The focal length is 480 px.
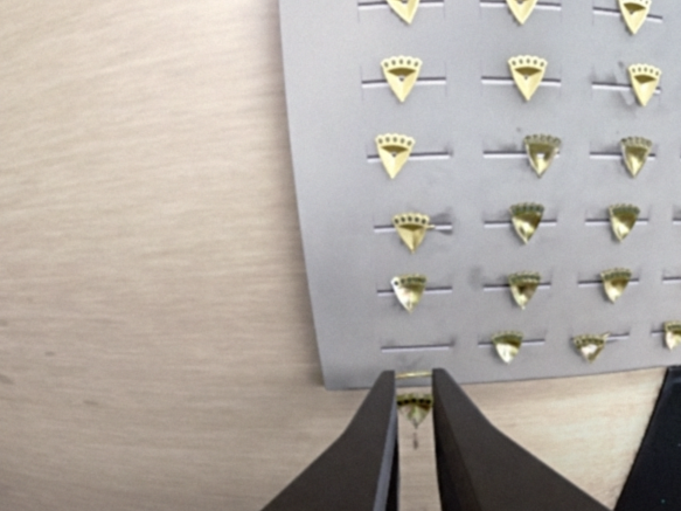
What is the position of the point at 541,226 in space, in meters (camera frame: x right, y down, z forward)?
(0.052, -0.008, 0.117)

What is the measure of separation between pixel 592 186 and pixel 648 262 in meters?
0.03

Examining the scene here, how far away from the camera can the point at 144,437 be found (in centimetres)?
18.2

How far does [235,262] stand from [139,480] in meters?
0.13

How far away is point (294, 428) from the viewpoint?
0.17 m

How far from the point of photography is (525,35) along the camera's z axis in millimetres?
100

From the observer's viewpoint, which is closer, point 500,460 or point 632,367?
point 500,460

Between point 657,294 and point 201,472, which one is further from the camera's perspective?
point 201,472

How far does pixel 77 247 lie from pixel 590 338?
167 millimetres

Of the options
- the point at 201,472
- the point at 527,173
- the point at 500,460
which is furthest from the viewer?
the point at 201,472

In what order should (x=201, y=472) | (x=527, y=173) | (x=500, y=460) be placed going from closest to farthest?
1. (x=500, y=460)
2. (x=527, y=173)
3. (x=201, y=472)

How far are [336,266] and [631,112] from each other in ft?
0.29

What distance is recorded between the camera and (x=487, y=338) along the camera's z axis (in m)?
0.13

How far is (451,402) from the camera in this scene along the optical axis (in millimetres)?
84

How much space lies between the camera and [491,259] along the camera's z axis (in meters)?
0.12

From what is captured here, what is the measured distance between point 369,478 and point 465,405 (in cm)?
2.9

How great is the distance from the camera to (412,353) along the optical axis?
136 millimetres

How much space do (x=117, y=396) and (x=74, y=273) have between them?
5.3cm

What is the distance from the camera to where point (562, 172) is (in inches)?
4.38

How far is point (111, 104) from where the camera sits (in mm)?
132

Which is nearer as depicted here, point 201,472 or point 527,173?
point 527,173

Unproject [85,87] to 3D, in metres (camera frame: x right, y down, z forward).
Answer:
(-0.080, -0.052, 0.130)

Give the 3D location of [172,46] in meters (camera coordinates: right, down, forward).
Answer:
(-0.049, -0.059, 0.124)
